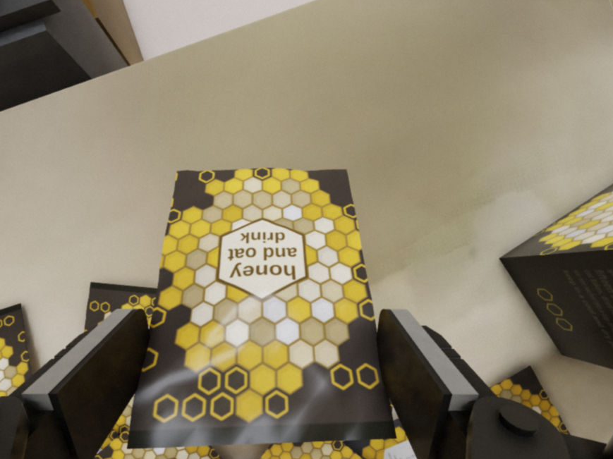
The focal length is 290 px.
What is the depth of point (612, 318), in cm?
16.4
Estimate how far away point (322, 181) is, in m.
0.124
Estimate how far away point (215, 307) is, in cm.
9.6
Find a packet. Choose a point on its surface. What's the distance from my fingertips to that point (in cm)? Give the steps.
Where the fingertips would meet: at (263, 332), depth ≈ 9.5 cm
Packet: at (254, 290), depth ≈ 9.6 cm
Ahead = object depth - fingertip depth = 9.6 - 9.5 = 0.1 cm
Right of the fingertips ≈ -0.3 cm
Down from the fingertips ≈ -1.3 cm
Total distance = √(ahead² + right² + down²) = √(0.1² + (-0.3)² + (-1.3)²) = 1.3 cm
